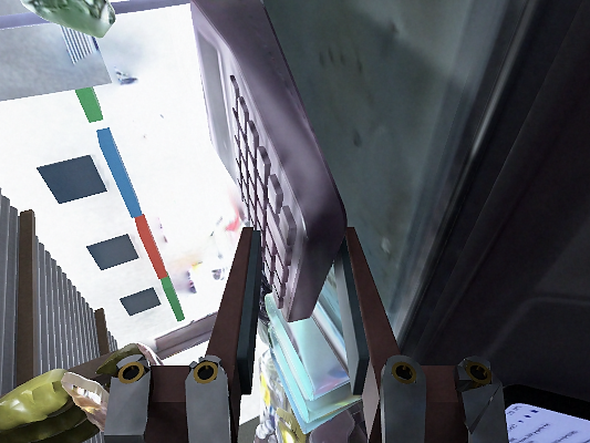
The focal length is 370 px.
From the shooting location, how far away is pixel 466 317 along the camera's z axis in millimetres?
159

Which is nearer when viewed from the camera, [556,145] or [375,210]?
[556,145]

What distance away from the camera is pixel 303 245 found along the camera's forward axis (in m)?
0.13

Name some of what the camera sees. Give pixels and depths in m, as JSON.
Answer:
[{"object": "translucent tub", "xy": [337, 394], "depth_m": 0.551}, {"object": "pink calculator", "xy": [291, 213], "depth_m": 0.132}]

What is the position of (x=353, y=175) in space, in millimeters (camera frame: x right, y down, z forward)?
(27, -21, 171)

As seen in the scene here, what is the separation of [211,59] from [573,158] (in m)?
0.16

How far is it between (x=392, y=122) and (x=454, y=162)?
0.03 metres

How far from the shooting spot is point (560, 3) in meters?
0.07

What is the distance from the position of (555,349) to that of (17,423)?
0.81 m

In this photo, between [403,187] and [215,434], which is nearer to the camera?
[215,434]

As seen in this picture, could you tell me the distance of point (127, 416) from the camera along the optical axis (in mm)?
83

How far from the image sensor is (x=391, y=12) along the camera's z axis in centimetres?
11.4

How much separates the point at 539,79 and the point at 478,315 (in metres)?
0.11

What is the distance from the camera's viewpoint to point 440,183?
0.398 feet

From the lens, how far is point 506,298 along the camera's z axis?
5.95 inches

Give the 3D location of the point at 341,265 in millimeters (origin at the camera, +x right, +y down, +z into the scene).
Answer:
(17, 16, 136)

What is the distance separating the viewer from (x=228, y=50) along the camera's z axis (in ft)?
0.54

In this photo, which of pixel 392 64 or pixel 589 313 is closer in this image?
pixel 392 64
